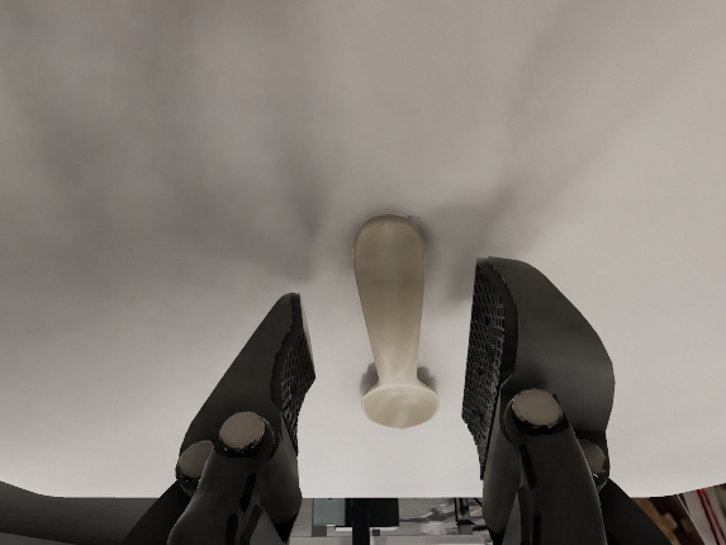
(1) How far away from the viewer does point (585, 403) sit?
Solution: 8.4 centimetres
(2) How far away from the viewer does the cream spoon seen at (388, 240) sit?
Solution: 12.2 centimetres
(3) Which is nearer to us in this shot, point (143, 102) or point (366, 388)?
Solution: point (143, 102)
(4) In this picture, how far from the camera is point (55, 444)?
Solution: 30.9 centimetres
